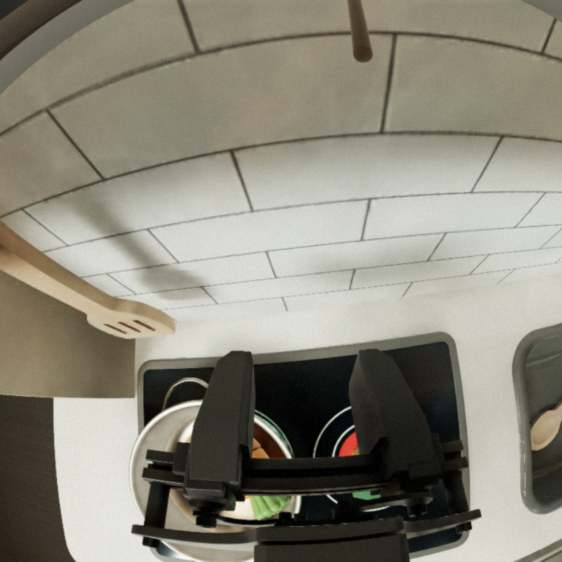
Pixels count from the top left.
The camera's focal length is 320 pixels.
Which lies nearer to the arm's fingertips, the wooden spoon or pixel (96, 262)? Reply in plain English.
Of the two candidates, the wooden spoon and pixel (96, 262), the one nearest the TCP is pixel (96, 262).
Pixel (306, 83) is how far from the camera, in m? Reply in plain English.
From where the picture was taken, pixel (306, 83) is about 0.076 m away.
